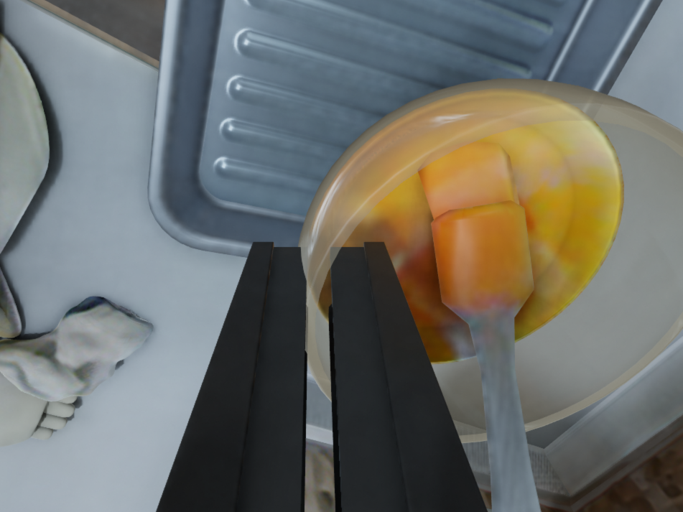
L/R offset from the gripper to the basting brush at column 477, row 225 ... 38 mm right
distance, fingertips to the white rag at column 79, row 343 ... 336 mm
the basting brush at column 477, row 225 camera distance ... 103 mm
